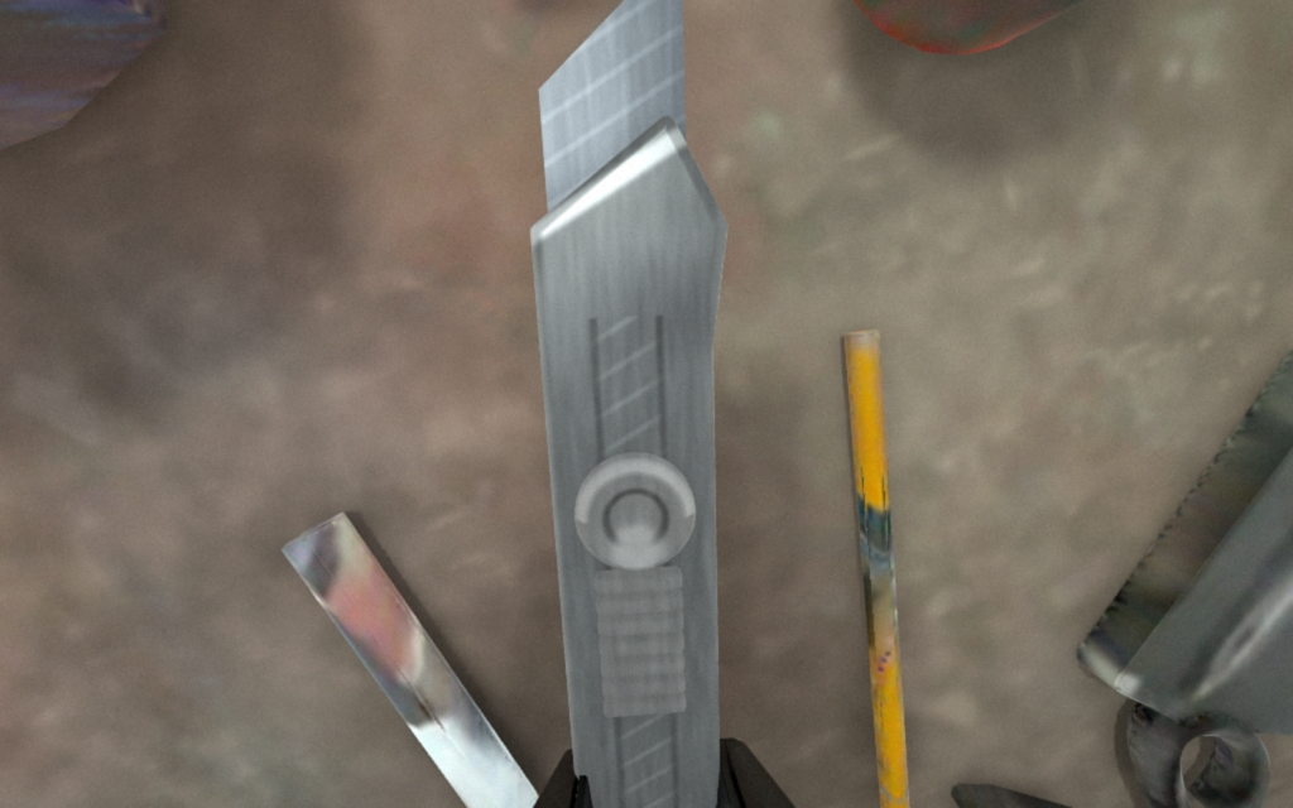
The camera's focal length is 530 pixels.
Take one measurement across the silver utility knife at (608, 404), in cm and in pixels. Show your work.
True size ≈ 2.1 cm
Edge pixels: (544, 404), (714, 404)
Size in pixels = 714 − 544 = 170 px
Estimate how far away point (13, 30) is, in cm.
8.4
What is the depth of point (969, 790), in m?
0.15
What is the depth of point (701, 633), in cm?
7.1
